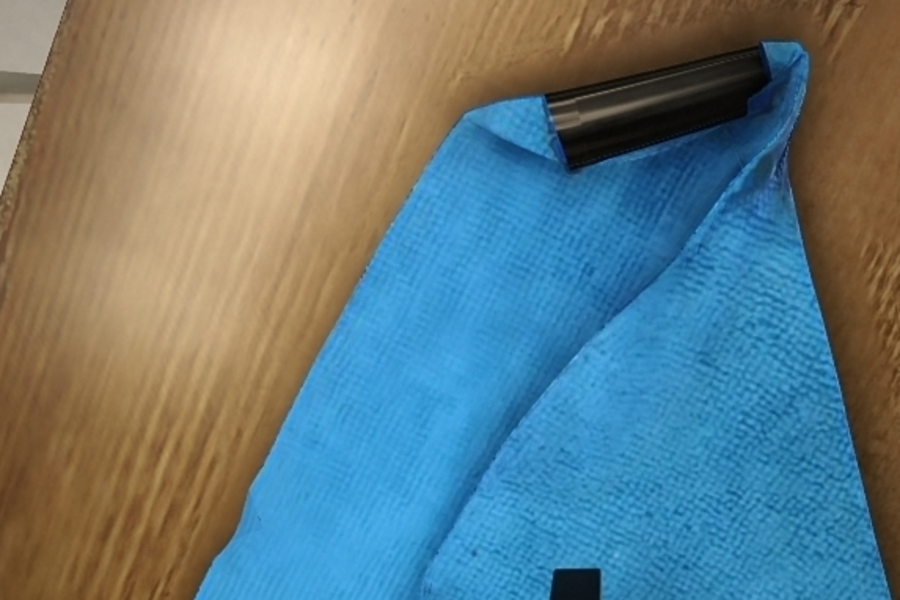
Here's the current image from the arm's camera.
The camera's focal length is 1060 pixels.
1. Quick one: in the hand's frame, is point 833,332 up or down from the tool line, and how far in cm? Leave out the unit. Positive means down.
-2.2
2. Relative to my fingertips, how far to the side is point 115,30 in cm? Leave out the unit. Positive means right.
-14.2
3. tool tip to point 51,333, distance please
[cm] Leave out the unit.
19.0
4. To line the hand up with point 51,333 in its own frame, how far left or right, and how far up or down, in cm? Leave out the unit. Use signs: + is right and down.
-16.4, -2.2
